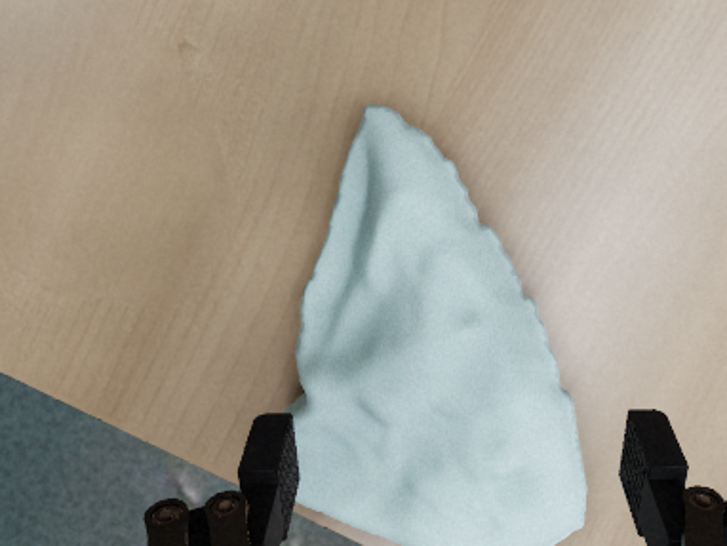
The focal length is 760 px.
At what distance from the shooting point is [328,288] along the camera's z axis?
26.3cm

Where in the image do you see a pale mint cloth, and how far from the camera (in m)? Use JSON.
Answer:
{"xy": [440, 360], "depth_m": 0.239}

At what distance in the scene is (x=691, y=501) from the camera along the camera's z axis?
13.1 centimetres

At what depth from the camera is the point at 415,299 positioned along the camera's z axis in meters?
0.241

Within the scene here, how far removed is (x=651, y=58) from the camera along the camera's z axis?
255 millimetres

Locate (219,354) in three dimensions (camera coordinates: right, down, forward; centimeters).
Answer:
(-5.0, 2.9, 27.4)

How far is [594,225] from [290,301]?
0.364 ft

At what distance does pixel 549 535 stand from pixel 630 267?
0.327ft

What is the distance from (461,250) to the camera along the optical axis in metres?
0.241

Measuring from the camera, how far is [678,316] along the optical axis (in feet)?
0.862

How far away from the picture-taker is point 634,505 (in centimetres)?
14.9

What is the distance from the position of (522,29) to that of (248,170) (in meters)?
0.106

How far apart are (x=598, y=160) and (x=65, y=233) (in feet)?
0.612

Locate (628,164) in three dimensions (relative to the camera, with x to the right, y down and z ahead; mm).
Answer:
(94, -38, 259)

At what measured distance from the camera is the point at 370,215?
251 mm
